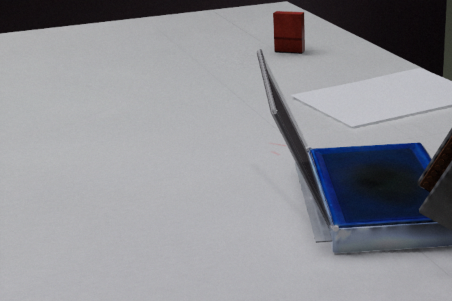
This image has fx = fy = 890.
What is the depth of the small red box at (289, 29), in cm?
95.4
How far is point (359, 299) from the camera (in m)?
0.491
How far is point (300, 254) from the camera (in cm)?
54.3
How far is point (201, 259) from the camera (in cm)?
54.1
